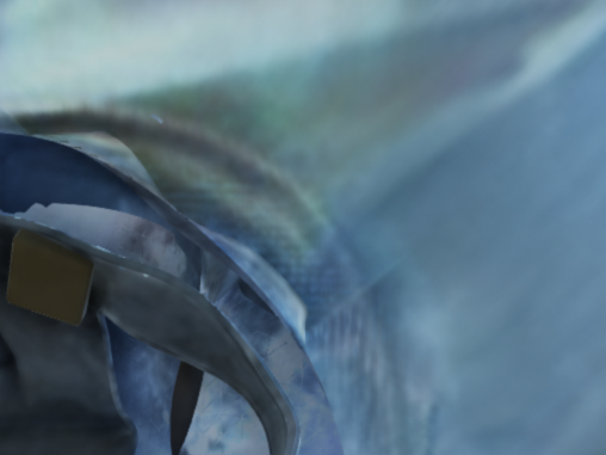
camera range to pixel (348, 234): 13.8 centimeters.
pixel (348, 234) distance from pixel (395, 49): 3.7 centimeters.
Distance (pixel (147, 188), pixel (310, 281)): 4.5 centimeters.
